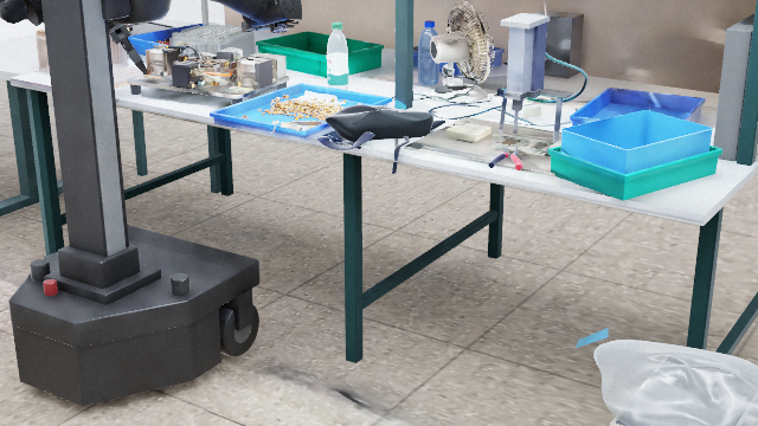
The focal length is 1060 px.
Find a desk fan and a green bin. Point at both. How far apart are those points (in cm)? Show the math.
Desk fan: at (460, 44), depth ≈ 322.0 cm
Green bin: at (643, 186), depth ≈ 240.7 cm
Gap in the image plane ≈ 57.7 cm
Depth gap = 322.0 - 240.7 = 81.3 cm
Total distance = √(gap in the image plane² + depth gap²) = √(57.7² + 81.3²) = 99.7 cm
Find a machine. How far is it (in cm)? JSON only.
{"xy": [185, 76], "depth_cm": 317.1}
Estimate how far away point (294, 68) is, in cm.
358.6
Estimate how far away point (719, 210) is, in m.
2.402
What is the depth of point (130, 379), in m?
2.909
